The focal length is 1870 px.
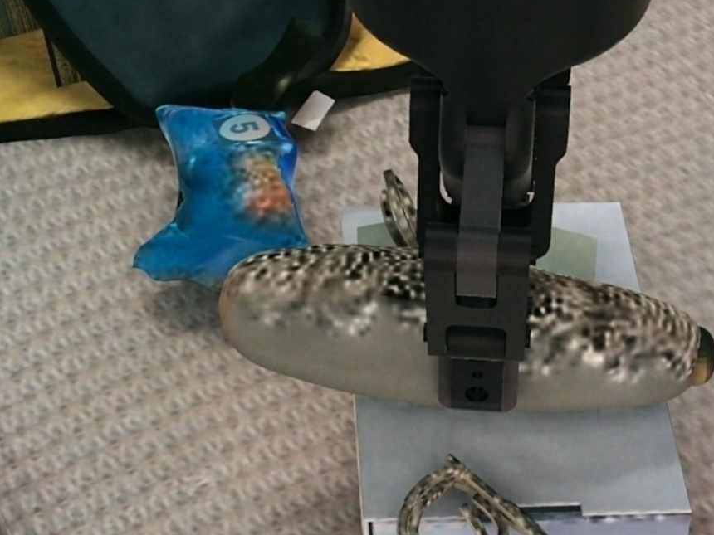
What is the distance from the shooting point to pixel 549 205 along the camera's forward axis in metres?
0.47

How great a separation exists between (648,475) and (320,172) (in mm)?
212

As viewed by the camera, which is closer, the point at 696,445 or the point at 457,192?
the point at 457,192

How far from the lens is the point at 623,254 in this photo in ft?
1.94

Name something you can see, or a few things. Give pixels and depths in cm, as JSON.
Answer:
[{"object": "blue snack packet", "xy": [257, 209], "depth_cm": 62.7}]

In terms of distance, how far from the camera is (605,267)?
1.929 feet

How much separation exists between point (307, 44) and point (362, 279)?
0.19m

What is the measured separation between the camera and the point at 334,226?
0.67 m

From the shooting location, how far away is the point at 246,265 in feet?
1.74

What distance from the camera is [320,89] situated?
0.71 m

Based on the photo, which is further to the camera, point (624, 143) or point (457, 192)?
point (624, 143)

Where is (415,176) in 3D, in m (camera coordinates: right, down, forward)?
(0.021, -0.033, 0.687)

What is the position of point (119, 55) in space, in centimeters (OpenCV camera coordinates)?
(-8.7, -7.8, 69.3)

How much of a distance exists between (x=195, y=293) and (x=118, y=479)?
0.282 ft

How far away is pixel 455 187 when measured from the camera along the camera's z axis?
45.3 cm

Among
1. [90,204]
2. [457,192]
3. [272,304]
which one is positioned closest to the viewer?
[457,192]

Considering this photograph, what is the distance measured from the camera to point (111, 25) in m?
0.69

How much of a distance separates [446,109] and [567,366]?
0.11 metres
